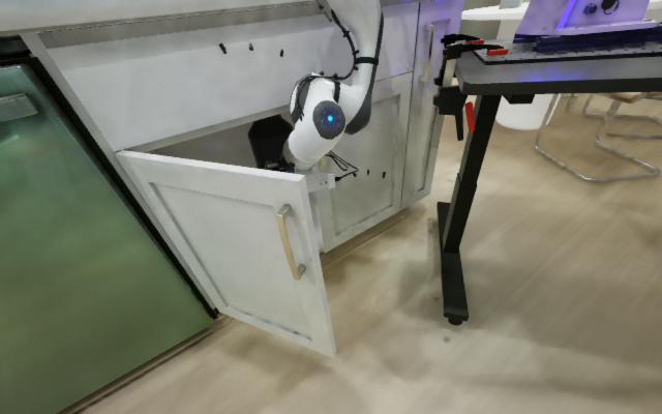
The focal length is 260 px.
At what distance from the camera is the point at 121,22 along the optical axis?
16.68 inches

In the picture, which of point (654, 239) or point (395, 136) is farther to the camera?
point (654, 239)

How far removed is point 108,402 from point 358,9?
1243 millimetres

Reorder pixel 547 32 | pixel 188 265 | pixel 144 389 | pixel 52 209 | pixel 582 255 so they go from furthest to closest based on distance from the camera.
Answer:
pixel 582 255, pixel 144 389, pixel 188 265, pixel 547 32, pixel 52 209

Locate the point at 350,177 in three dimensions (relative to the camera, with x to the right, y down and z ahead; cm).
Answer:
(6.9, -10.6, 92.0)

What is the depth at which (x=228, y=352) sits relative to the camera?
854 mm

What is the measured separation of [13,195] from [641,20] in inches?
46.85

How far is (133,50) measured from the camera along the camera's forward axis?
45.5 cm

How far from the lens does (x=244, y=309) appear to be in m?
0.786

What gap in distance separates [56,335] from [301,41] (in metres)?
0.905

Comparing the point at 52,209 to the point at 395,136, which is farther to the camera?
the point at 395,136

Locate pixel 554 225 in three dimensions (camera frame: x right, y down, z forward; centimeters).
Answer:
(102.3, 8.3, 116.7)

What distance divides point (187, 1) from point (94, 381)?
3.273 feet

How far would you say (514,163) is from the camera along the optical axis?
1.610 metres

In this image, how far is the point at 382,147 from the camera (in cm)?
93.9

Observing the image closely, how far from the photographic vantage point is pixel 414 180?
1158 millimetres

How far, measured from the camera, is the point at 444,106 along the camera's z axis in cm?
62.7
